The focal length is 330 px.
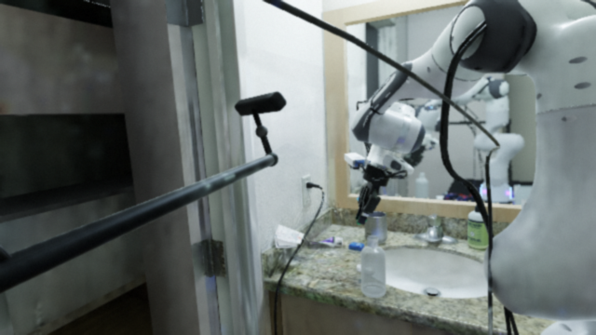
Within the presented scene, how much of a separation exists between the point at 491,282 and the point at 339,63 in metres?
1.126

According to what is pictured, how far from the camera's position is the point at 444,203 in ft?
4.126

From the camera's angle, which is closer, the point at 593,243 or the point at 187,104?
the point at 593,243

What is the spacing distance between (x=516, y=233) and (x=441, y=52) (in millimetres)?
347

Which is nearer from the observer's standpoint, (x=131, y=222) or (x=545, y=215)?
(x=131, y=222)

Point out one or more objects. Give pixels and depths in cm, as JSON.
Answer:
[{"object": "clear bottle", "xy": [368, 260], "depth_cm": 86.8}, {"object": "tap", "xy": [439, 236], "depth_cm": 120.3}, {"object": "black power cord", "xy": [312, 185], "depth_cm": 126.0}]

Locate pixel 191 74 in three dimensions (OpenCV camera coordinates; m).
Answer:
(-0.315, -0.273, 0.965)

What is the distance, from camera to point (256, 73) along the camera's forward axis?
3.193 feet

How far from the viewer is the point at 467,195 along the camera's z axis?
1.228 metres

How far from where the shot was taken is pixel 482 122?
1169 mm

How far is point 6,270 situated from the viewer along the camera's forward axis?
210 millimetres

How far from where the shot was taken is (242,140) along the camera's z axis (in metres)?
0.911

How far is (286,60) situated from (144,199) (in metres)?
0.929

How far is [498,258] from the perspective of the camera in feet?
1.281

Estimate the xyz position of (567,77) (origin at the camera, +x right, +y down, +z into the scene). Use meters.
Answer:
(0.307, -0.102, 0.373)

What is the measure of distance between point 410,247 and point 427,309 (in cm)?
42.0

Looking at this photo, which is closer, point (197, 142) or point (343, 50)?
point (197, 142)

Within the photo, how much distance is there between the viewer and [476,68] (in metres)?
0.467
